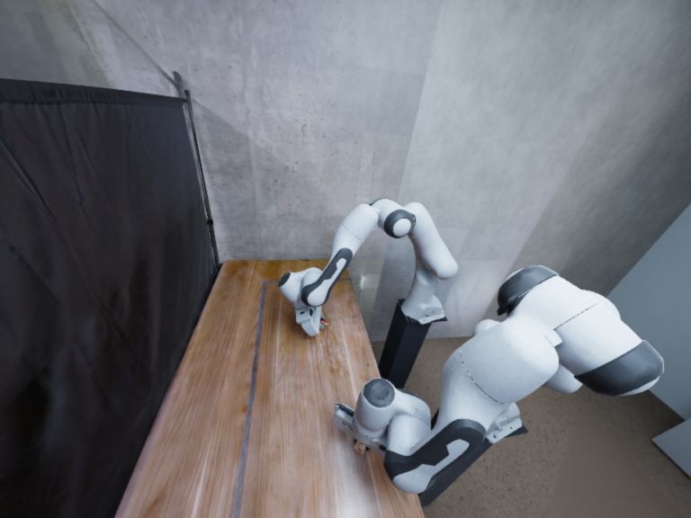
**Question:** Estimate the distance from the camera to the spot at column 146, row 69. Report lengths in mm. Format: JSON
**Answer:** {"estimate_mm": 959}

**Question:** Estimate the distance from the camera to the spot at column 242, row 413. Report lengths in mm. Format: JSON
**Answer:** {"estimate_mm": 757}

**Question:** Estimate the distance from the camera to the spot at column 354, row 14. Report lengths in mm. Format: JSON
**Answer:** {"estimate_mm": 960}

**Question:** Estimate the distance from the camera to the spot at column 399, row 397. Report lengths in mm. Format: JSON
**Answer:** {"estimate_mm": 544}

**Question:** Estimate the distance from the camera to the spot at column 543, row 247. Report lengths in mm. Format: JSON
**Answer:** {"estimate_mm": 1809}

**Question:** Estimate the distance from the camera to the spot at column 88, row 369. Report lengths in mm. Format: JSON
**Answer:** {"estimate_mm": 512}

